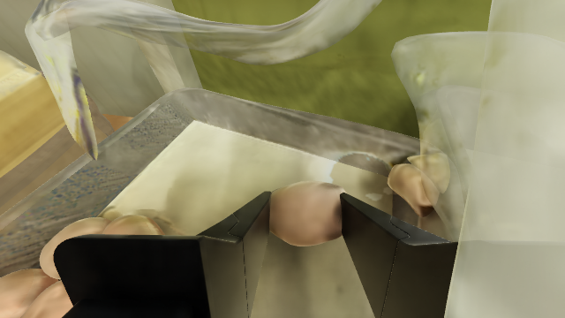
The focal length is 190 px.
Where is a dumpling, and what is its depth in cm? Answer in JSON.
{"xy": [303, 223], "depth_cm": 8.7}
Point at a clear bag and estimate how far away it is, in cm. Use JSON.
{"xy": [214, 36], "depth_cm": 12.2}
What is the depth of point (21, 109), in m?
0.120
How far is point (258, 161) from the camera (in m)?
0.170
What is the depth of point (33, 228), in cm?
11.4
